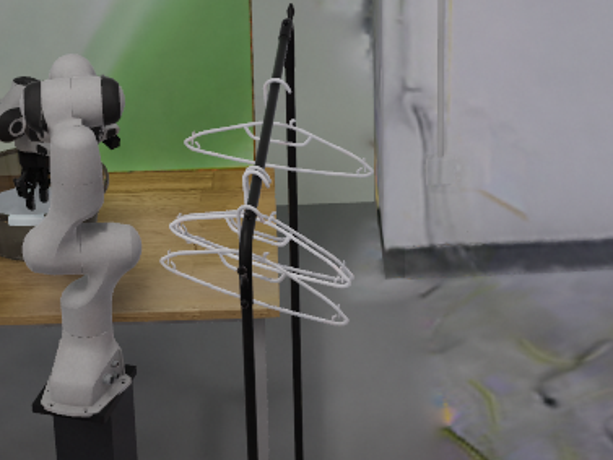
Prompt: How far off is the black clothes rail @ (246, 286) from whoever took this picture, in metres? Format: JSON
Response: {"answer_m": 3.86}

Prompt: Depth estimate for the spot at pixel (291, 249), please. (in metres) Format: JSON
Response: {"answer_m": 4.96}

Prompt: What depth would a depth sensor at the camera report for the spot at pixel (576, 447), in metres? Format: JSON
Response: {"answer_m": 5.73}

